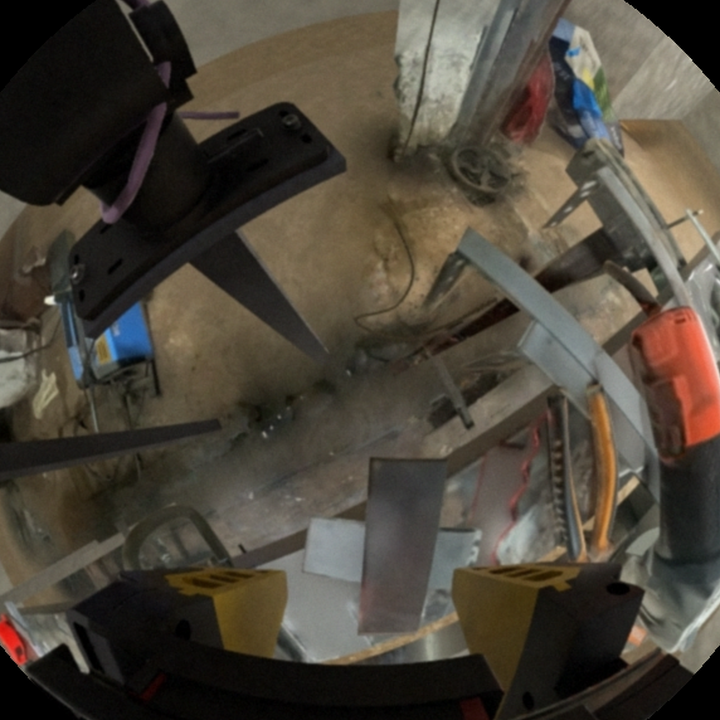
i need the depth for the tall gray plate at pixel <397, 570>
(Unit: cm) 14.8
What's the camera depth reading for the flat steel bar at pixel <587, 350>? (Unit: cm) 16.6
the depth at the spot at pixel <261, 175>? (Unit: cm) 15.5
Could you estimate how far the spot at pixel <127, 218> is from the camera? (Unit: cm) 12.7
